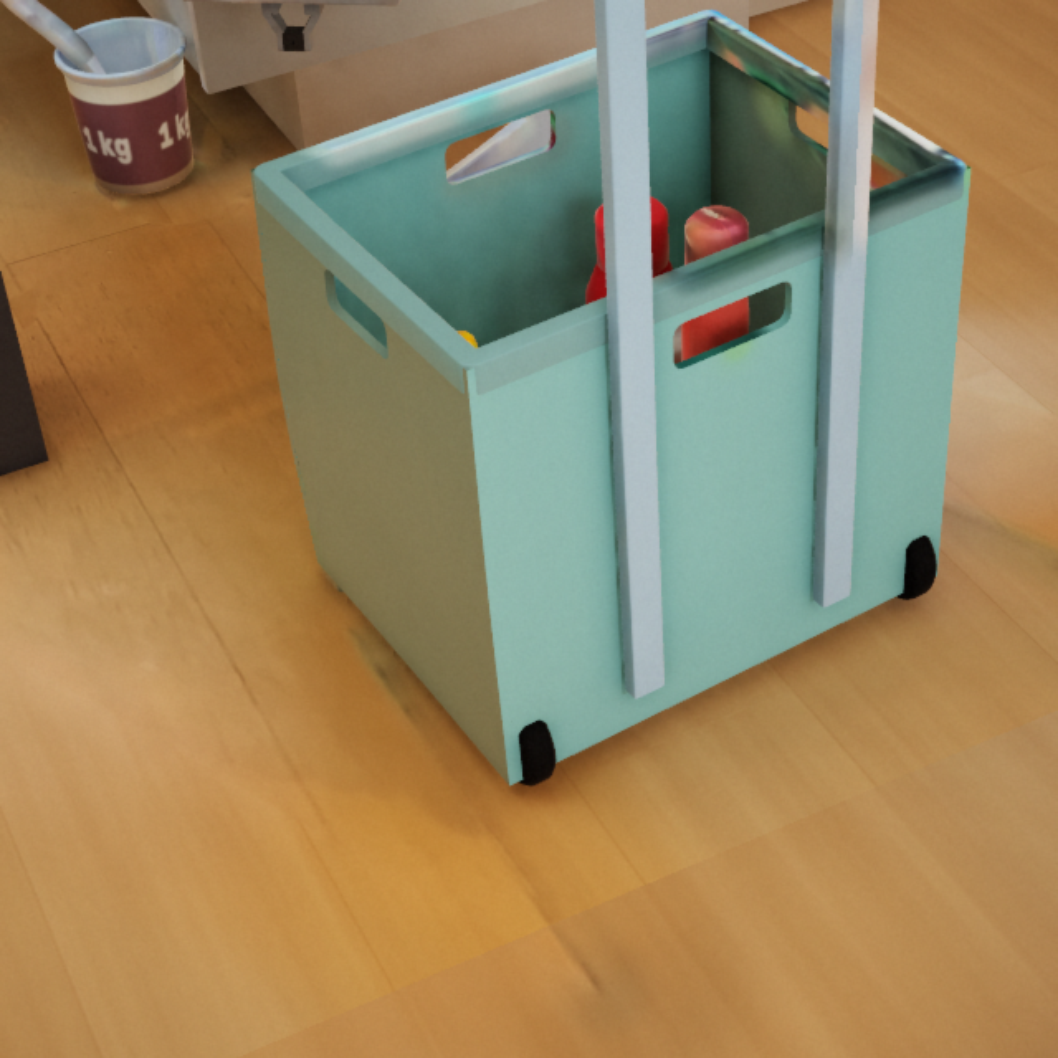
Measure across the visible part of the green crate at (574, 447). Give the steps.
Physical size ≈ 53.4 cm
Edges: (307, 519), (968, 194)
Size in pixels = √((968 − 307)² + (519 − 194)²) = 737 px
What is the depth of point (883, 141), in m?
1.426
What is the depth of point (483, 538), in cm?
132.4
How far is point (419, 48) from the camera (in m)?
2.172
